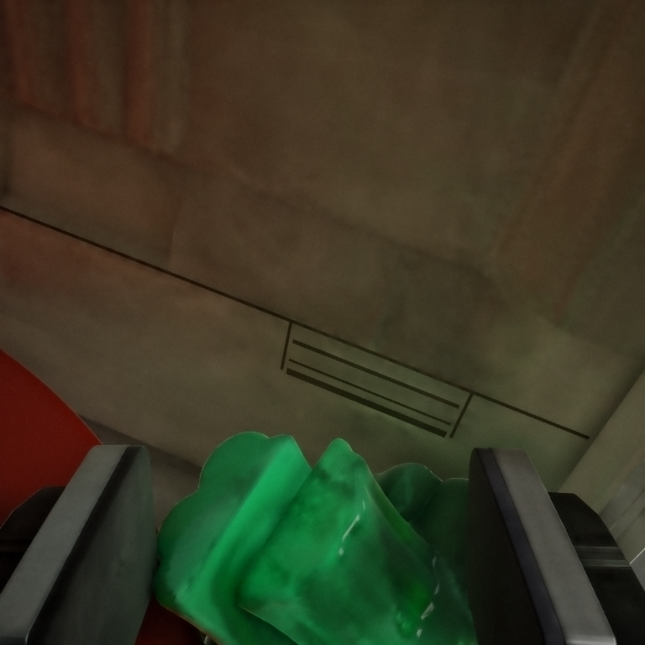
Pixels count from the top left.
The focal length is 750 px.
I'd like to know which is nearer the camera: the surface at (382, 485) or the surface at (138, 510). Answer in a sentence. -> Of the two, the surface at (382, 485) and the surface at (138, 510), the one nearest the camera is the surface at (138, 510).
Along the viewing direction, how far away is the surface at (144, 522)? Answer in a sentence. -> Measured from the camera, the surface at (144, 522) is 3.8 inches away.
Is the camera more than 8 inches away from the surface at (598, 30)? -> no
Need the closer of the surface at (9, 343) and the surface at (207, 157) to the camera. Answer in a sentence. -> In the depth comparison of the surface at (9, 343) and the surface at (207, 157), the closer one is the surface at (207, 157).
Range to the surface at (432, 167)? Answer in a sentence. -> The surface at (432, 167) sits 4.4 inches from the camera.
